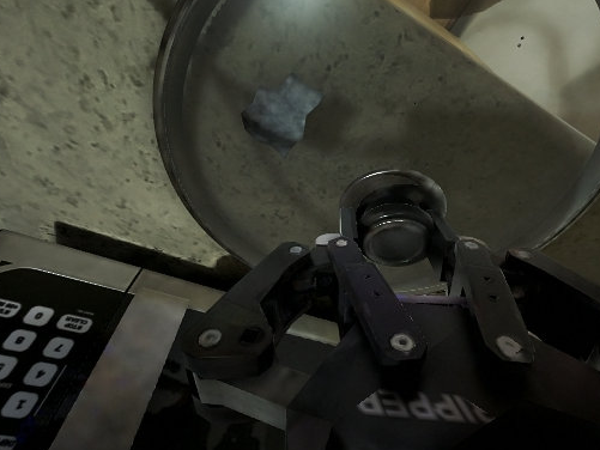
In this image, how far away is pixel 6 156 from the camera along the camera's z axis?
0.736 ft

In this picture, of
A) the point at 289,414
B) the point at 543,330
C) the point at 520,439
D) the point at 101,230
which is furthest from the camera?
the point at 101,230

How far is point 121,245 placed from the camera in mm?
282

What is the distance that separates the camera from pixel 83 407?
0.158 m

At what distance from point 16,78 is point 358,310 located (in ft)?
0.719

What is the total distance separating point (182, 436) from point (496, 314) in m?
0.197

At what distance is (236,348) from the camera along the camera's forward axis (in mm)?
78

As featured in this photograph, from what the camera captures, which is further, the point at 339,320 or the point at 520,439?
the point at 339,320

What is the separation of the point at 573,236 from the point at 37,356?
36.9cm

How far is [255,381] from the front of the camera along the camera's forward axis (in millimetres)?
80

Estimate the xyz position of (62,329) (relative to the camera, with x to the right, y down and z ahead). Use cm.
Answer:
(-13.9, 6.3, 20.8)

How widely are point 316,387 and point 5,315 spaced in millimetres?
216

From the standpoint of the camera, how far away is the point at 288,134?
143 mm

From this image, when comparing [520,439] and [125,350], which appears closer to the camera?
[520,439]

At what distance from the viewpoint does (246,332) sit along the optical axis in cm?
8.4

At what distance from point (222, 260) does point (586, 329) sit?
250 millimetres

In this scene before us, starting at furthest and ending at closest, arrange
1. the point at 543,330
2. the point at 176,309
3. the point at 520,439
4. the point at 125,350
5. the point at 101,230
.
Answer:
1. the point at 101,230
2. the point at 176,309
3. the point at 125,350
4. the point at 543,330
5. the point at 520,439

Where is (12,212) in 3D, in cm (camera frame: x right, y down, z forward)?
(-21.4, -1.0, 26.5)

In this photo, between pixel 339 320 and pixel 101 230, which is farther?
pixel 101 230

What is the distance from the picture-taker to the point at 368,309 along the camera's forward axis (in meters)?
0.081

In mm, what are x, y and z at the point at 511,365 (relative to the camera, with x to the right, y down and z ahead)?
(48, 31, 63)

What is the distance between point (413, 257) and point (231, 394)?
11.1 cm

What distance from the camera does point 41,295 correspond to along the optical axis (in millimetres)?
215
